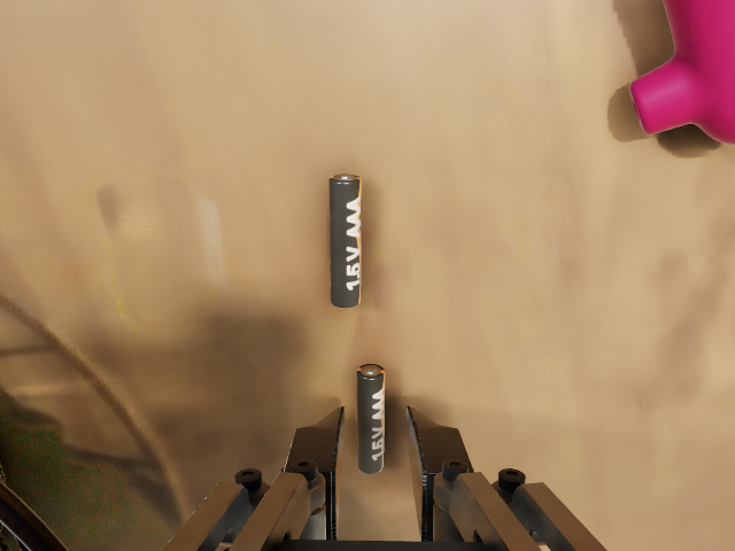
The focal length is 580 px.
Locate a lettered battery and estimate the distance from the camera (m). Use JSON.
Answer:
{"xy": [365, 414], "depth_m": 0.210}

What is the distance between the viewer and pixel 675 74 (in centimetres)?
15.7

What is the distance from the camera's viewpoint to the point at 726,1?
139 mm

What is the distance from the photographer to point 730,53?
14.4 cm

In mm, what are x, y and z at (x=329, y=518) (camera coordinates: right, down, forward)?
(-10, 62, 147)

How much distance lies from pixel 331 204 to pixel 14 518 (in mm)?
114

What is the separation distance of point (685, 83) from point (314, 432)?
0.141 meters

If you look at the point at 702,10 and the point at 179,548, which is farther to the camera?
the point at 702,10

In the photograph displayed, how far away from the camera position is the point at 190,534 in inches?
4.16

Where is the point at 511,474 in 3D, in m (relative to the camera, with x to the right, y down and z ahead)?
(0.034, 0.047, 0.135)

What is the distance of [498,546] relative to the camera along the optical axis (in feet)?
0.345

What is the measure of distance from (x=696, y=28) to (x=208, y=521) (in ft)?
0.532

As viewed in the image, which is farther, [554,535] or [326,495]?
[326,495]

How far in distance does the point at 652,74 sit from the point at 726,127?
0.081ft

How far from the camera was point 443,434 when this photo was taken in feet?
0.546

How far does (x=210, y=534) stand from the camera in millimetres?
107

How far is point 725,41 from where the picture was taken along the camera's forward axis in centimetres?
14.4

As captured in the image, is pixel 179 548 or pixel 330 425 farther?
pixel 330 425
